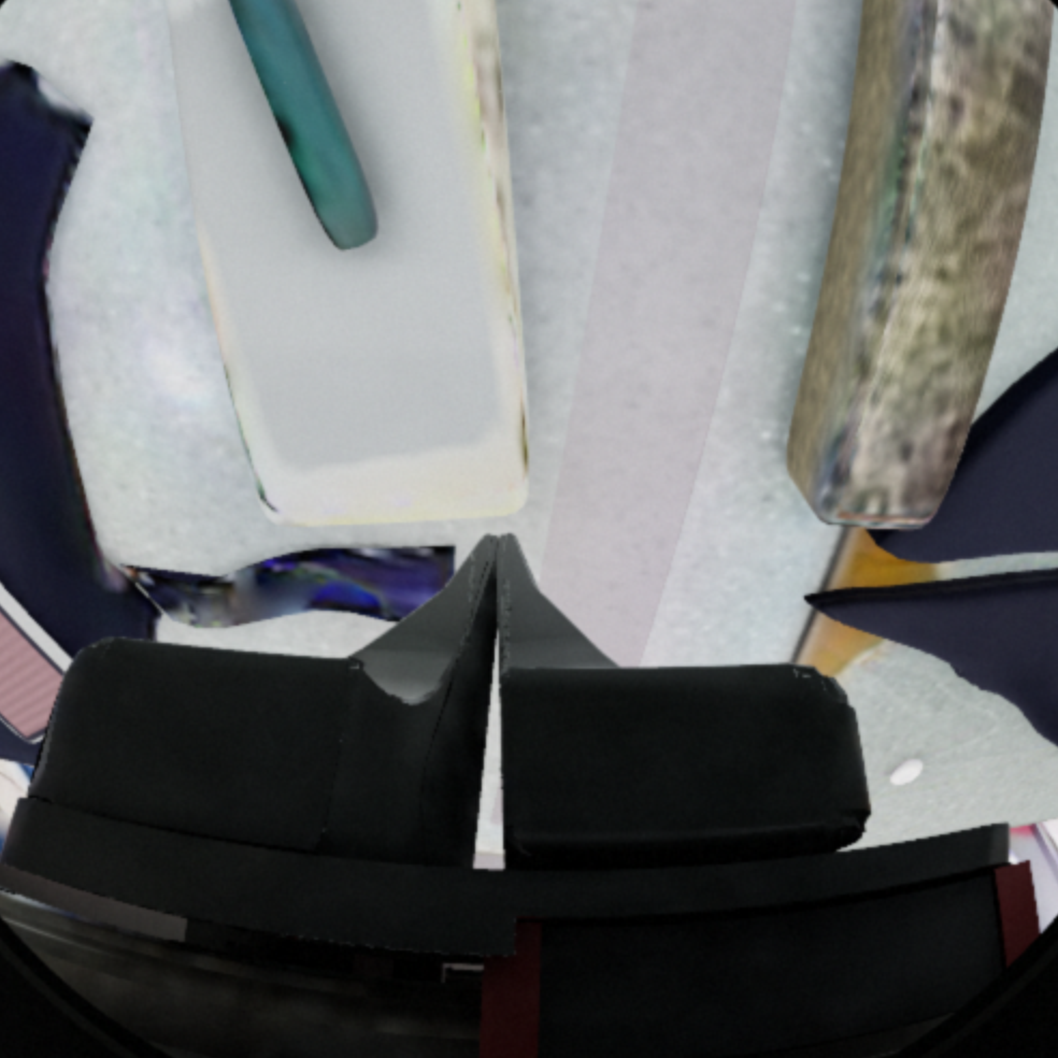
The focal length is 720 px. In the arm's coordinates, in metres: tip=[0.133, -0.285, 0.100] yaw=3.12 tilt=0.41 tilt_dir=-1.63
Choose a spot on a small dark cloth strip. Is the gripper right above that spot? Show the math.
Small dark cloth strip: pixel (183, 594)
Spot straight below the gripper: (502, 420)
Error right in the picture ≈ -0.139 m
Error up in the picture ≈ -0.101 m
Picture right, in the arm's axes = (cos(yaw), sin(yaw)) = (cos(3.12), sin(3.12)) = (-1.000, 0.022)
Picture up, in the arm's axes = (-sin(yaw), cos(yaw)) = (-0.022, -1.000)
Move = error right × picture right + error up × picture up = -0.139 × (-1.000, 0.022) + (-0.101) × (-0.022, -1.000) = (0.141, 0.098) m
Goal = tip + move = (0.133, -0.285) + (0.141, 0.098) = (0.274, -0.187) m
Length of the move = √(0.141² + 0.098²) = 0.172 m
Lined up (within 0.02 m)? 0.172 ≥ 0.02, so no
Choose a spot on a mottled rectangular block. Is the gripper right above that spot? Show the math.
Mottled rectangular block: pixel (906, 198)
Spot straight below the gripper: (502, 420)
Error right in the picture ≈ 0.112 m
Error up in the picture ≈ 0.068 m
Picture right, in the arm's axes = (cos(yaw), sin(yaw)) = (cos(3.12), sin(3.12)) = (-1.000, 0.022)
Picture up, in the arm's axes = (-sin(yaw), cos(yaw)) = (-0.022, -1.000)
Move = error right × picture right + error up × picture up = 0.112 × (-1.000, 0.022) + 0.068 × (-0.022, -1.000) = (-0.113, -0.066) m
Goal = tip + move = (0.133, -0.285) + (-0.113, -0.066) = (0.020, -0.351) m
Length of the move = √((-0.113)² + (-0.066)²) = 0.131 m
Lined up (within 0.02 m)? 0.131 ≥ 0.02, so no
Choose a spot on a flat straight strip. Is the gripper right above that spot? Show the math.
Flat straight strip: pixel (631, 370)
Spot straight below the gripper: (502, 420)
Error right in the picture ≈ 0.042 m
Error up in the picture ≈ -0.001 m
Picture right, in the arm's axes = (cos(yaw), sin(yaw)) = (cos(3.12), sin(3.12)) = (-1.000, 0.022)
Picture up, in the arm's axes = (-sin(yaw), cos(yaw)) = (-0.022, -1.000)
Move = error right × picture right + error up × picture up = 0.042 × (-1.000, 0.022) + (-0.001) × (-0.022, -1.000) = (-0.042, 0.002) m
Goal = tip + move = (0.133, -0.285) + (-0.042, 0.002) = (0.091, -0.283) m
Length of the move = √((-0.042)² + 0.002²) = 0.042 m
Lined up (within 0.02 m)? 0.042 ≥ 0.02, so no
